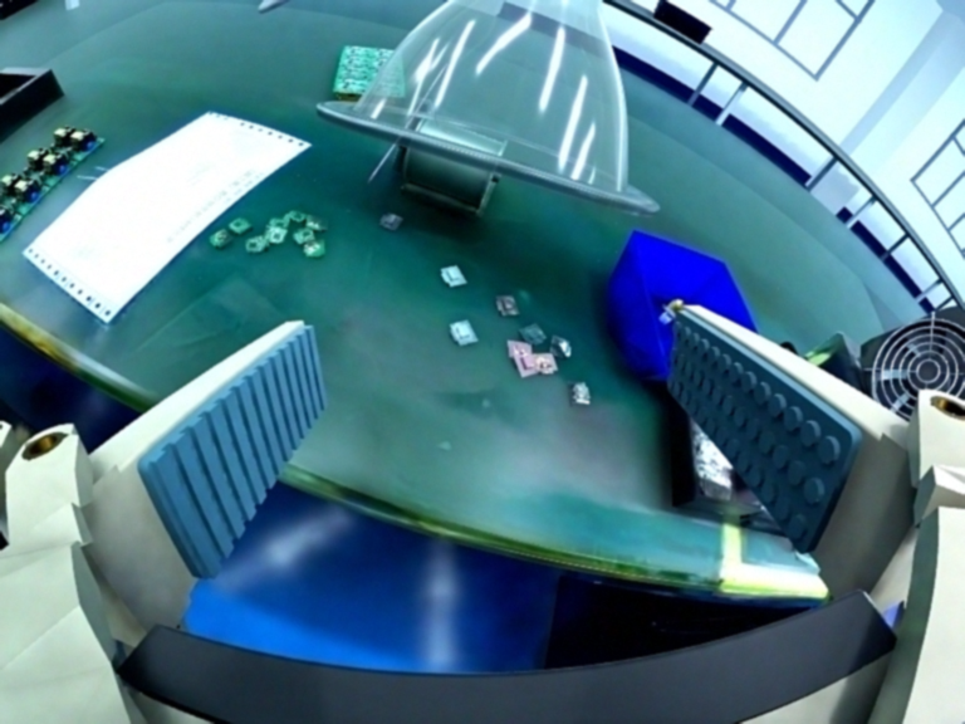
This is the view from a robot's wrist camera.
Input: What's the image-vertical offset of the white paper sheet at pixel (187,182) from the gripper's line in the wrist camera?
Output: up 7.1 centimeters
Input: Along the gripper's pointing direction, would the spot at pixel (491,226) lie beyond a 10 centimeters advance? (yes/no)
Output: yes
Input: How much left-right adjustment before the fingers are lined up with the clear cover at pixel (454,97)?
Output: left 1.3 centimeters
Input: From where this photo was taken, how far away is the white paper sheet?
Output: 26.7 centimeters
Input: How far from the tips of my gripper is the spot at pixel (953,348)?
Output: 40.8 centimeters
Input: How much approach distance remains between the fingertips and the clear cover?
Output: 6.4 centimeters
